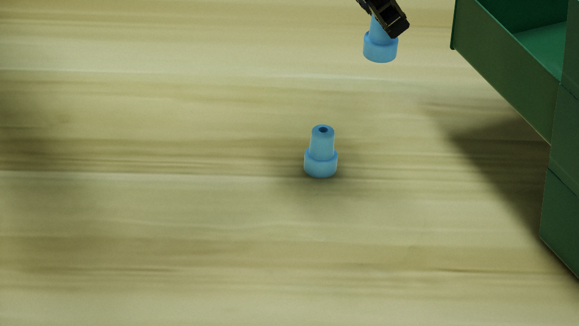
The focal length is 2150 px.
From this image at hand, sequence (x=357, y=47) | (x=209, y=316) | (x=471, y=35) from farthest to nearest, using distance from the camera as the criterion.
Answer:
1. (x=357, y=47)
2. (x=471, y=35)
3. (x=209, y=316)

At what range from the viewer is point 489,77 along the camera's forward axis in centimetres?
167.1

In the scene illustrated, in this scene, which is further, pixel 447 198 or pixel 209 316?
pixel 447 198

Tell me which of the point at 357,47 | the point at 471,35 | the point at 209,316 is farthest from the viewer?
the point at 357,47

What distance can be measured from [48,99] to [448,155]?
1.090 ft

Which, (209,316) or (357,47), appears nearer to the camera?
(209,316)

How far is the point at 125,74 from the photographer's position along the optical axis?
5.930ft

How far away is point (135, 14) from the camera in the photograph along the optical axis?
6.184ft

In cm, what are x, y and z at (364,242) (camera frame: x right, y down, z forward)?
(5.8, 6.1, 164.1)

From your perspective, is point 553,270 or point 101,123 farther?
point 101,123

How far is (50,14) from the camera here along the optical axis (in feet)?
6.16

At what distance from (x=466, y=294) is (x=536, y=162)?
0.608ft

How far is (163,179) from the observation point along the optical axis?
5.550 ft

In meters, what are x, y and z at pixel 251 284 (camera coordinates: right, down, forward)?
(-0.028, 0.090, 1.591)

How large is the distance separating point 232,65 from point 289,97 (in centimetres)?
6.6

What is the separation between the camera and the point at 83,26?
1.86 meters

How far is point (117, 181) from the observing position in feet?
5.53

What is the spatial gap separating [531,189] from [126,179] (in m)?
0.32

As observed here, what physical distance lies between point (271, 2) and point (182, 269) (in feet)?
1.28

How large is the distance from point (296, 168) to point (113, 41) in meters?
0.23

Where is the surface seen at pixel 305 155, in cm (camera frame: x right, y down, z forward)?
(1.3, -0.6, 170.3)

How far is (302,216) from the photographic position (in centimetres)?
166.3

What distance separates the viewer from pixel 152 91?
5.871ft
